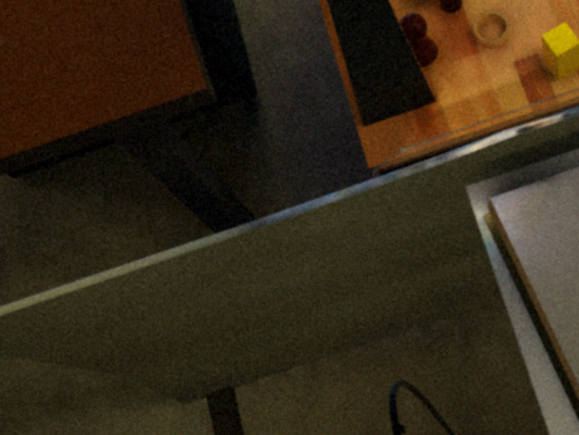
The real-world distance between the yellow block at (555, 54) and the surface at (367, 382) is approximately 0.71 m.
From the lens, the yellow block at (555, 54) is about 1.03 m away.
The depth of the surface at (373, 264) is 1.23 m.
Comparing the surface at (40, 268) and the surface at (538, 22), the smaller distance from the camera belongs to the surface at (538, 22).
The vector from the surface at (481, 418) to the surface at (121, 165) has a length of 0.74 m.
Looking through the camera, the surface at (546, 93) is about 1.09 m away.
By my estimate, the surface at (367, 382) is 1.59 m from the camera.
The range from the camera to the surface at (481, 418) is 1.53 m.
